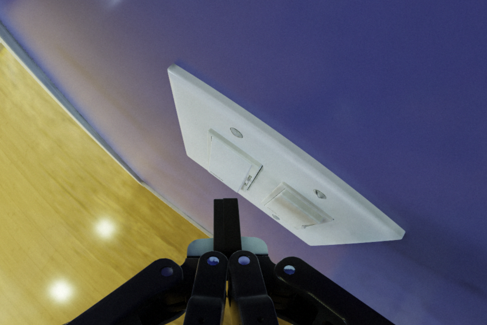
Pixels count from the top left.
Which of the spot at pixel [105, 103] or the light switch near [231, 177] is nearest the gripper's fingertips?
light switch near [231, 177]

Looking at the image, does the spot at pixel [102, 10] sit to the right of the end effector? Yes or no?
no

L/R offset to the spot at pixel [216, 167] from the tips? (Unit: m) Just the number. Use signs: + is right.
-0.004

